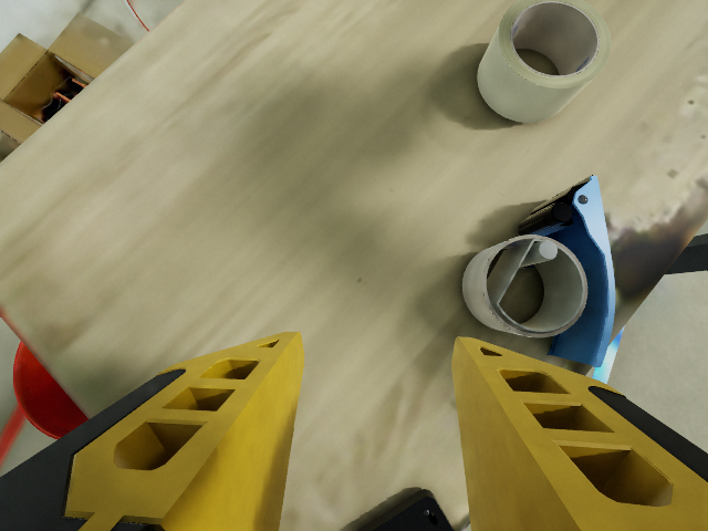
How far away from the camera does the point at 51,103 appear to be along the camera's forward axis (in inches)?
42.92

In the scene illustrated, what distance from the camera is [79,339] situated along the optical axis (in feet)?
0.913

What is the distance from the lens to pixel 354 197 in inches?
11.58

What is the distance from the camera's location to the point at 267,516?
64mm

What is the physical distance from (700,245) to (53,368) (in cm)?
81.6

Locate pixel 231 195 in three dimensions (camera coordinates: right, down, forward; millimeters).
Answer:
(-127, -73, 297)

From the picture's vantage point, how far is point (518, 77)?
25.9cm

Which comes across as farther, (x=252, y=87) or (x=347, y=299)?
(x=252, y=87)

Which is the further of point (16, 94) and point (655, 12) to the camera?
point (16, 94)

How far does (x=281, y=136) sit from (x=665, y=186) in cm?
39.9

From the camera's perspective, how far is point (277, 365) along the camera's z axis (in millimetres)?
71

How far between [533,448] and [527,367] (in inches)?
1.12

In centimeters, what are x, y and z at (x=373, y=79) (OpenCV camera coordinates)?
(2.1, -20.5, 31.3)

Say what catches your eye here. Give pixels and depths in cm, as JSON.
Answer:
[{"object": "off-white tape roll", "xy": [584, 31], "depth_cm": 27.1}, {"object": "empty grey tape core", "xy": [477, 291], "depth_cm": 24.1}]

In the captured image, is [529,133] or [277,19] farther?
[277,19]

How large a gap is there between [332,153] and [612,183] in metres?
0.289

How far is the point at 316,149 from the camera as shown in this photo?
0.992 ft

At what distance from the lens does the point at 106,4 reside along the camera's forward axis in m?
1.211
